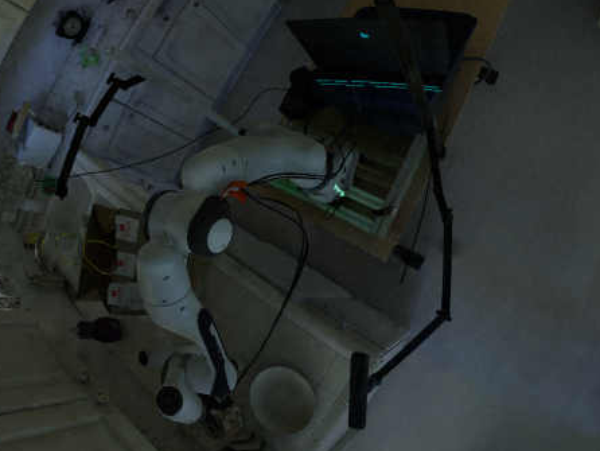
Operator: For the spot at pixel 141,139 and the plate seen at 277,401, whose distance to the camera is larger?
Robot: Seen from the camera, of the spot at pixel 141,139 and the plate seen at 277,401 the further one is the spot at pixel 141,139.
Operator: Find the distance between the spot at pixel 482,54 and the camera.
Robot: From where the picture was taken, the spot at pixel 482,54 is about 1.15 meters away.
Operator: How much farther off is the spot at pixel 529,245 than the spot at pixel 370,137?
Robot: The depth gap between the spot at pixel 370,137 and the farther spot at pixel 529,245 is 0.40 meters.
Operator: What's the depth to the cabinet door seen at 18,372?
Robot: The depth at the cabinet door seen at 18,372 is 0.64 meters.
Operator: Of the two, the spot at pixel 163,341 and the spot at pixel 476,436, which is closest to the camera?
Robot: Of the spot at pixel 476,436 and the spot at pixel 163,341, the one nearer the lens is the spot at pixel 163,341.
